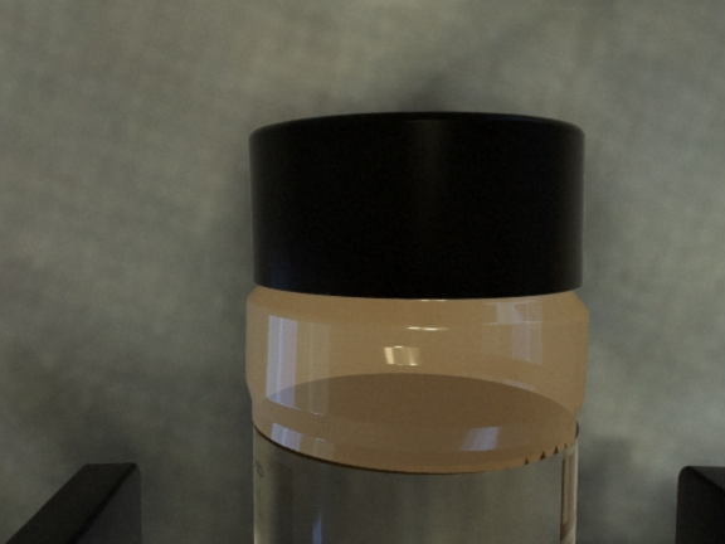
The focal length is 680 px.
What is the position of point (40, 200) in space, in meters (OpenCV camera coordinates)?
(-0.054, -0.012, 0.112)

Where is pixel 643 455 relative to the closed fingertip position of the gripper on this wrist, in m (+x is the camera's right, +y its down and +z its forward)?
(0.043, -0.003, 0.020)

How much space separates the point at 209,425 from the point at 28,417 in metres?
0.031

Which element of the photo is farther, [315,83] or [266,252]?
[315,83]

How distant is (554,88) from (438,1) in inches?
0.93

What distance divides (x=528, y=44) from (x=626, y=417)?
65 millimetres

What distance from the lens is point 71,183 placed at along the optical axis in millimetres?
112

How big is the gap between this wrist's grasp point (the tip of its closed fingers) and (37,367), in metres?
0.066

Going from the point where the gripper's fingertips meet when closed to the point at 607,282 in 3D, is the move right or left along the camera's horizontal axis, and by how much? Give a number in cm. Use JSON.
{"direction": "right", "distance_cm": 3.5}

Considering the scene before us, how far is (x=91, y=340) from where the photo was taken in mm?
116

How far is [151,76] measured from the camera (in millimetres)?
111

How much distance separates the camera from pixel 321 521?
0.253ft

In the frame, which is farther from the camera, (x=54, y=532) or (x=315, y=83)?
(x=315, y=83)

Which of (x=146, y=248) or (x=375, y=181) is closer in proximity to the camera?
(x=375, y=181)

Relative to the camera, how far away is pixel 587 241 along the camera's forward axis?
11.5 cm

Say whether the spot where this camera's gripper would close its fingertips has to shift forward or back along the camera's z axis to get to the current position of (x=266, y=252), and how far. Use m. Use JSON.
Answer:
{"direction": "back", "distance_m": 0.018}

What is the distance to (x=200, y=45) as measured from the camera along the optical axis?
0.111 m

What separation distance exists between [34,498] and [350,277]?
79 mm

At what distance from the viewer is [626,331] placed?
0.117 metres

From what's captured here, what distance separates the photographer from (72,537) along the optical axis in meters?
0.068

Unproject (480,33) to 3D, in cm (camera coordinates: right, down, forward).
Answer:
(1.9, -3.9, 11.2)

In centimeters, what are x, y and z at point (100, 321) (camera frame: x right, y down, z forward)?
(-4.5, 0.9, 11.6)

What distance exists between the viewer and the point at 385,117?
0.071m

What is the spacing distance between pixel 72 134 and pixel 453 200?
0.233ft
